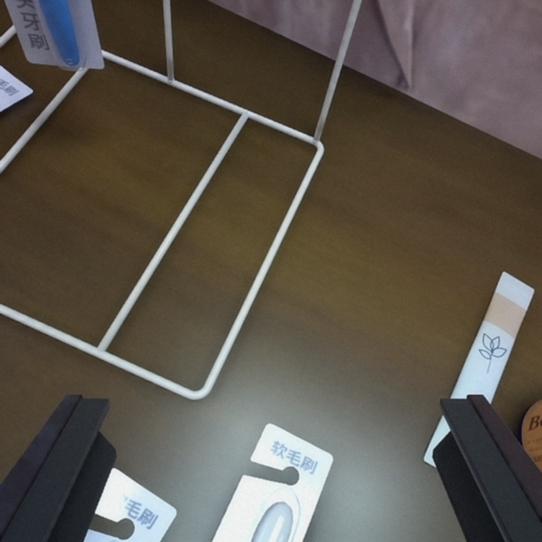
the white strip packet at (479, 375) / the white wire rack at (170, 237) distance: 208 millimeters
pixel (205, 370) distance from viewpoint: 299 millimeters
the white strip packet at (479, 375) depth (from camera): 314 millimeters
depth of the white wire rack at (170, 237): 330 millimeters
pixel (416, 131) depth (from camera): 406 millimeters
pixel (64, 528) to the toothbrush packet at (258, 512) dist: 163 millimeters
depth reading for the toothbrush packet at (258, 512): 262 millimeters
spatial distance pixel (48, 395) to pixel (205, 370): 85 millimeters
